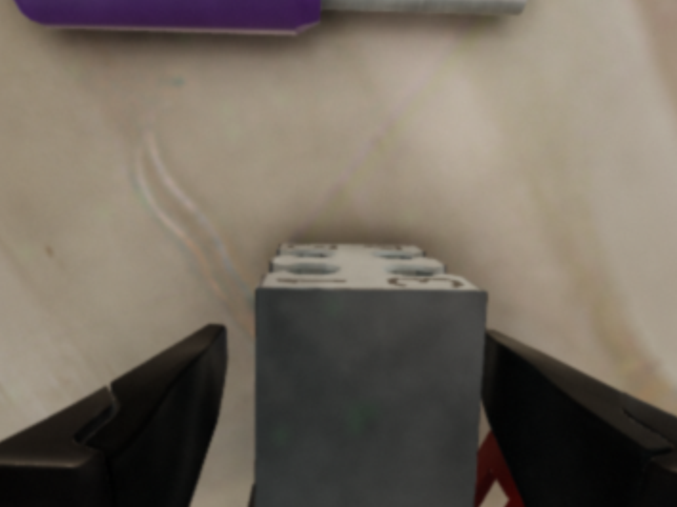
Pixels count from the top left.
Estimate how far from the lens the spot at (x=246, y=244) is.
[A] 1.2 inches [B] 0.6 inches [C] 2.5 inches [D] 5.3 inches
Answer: D
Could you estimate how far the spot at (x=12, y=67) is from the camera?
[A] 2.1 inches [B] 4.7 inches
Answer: B
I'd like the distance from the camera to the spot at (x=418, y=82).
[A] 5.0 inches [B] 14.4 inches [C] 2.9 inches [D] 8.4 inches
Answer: A
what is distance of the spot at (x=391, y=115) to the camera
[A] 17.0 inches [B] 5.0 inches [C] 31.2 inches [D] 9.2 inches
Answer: B
